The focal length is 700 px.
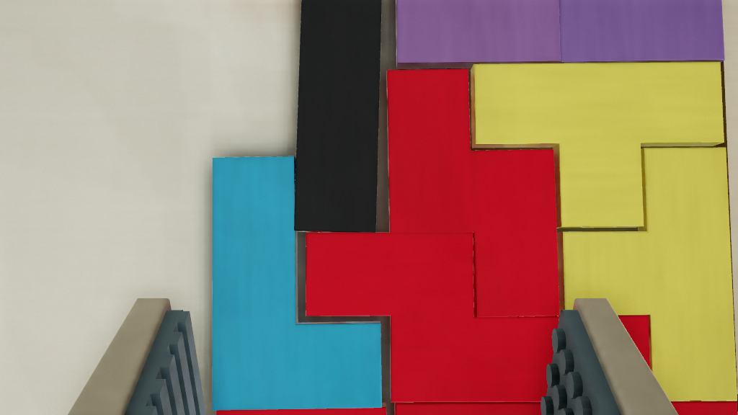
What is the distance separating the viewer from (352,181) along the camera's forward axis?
4.96 inches

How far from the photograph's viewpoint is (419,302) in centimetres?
12.4

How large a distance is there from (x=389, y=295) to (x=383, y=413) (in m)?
0.021

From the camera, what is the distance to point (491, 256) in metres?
0.125

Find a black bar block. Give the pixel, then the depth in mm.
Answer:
(333, 65), 128 mm

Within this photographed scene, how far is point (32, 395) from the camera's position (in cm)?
12.8

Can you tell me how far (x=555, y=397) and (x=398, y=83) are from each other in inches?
2.45

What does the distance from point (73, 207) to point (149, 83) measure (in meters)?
0.027

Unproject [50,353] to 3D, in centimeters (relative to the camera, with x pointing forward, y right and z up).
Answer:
(12.8, -5.8, -2.7)

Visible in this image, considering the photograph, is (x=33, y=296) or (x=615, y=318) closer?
(x=615, y=318)

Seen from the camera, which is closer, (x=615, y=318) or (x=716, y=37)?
(x=615, y=318)

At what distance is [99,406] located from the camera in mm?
76

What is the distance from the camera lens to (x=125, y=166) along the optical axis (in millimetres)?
131

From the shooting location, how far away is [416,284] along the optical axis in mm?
125

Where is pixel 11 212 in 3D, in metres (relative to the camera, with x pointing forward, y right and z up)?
(0.131, -0.066, -0.001)

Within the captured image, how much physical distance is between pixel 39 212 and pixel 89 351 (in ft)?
0.090

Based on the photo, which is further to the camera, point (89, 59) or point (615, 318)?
point (89, 59)

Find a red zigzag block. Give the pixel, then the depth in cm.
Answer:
(522, 348), 12.4 cm

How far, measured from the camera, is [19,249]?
13.0 centimetres
